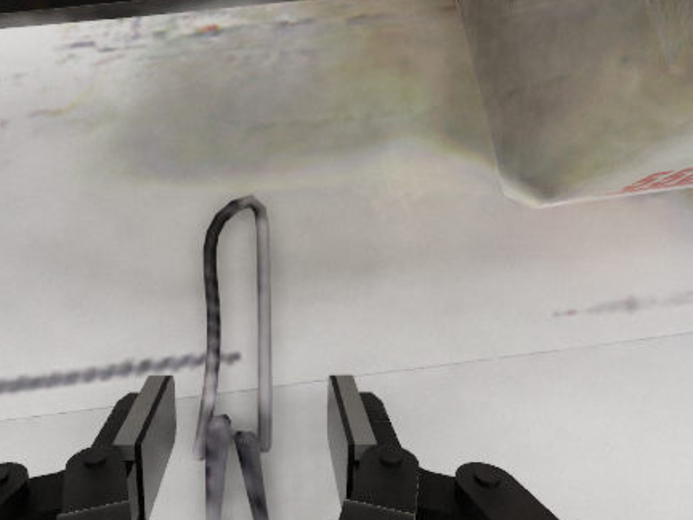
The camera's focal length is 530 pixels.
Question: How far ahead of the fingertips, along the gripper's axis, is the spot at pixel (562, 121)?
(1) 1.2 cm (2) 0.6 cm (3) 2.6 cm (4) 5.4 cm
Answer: (3)

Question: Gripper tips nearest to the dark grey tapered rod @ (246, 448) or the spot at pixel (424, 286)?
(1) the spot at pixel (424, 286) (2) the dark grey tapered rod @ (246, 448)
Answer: (2)

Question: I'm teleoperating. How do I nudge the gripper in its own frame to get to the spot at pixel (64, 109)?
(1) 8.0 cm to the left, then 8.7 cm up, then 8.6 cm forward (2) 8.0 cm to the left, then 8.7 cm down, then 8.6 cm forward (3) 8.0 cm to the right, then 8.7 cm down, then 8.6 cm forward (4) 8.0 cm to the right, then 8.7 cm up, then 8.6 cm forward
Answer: (1)

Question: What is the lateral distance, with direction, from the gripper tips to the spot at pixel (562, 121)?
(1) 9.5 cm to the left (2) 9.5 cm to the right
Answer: (2)

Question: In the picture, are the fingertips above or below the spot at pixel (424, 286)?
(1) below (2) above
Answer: (1)

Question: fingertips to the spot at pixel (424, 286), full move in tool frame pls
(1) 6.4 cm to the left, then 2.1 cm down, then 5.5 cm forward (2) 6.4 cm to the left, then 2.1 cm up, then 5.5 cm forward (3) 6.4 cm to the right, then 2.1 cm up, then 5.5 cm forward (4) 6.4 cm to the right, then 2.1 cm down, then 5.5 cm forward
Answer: (3)

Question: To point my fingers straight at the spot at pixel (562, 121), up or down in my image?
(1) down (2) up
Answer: (2)

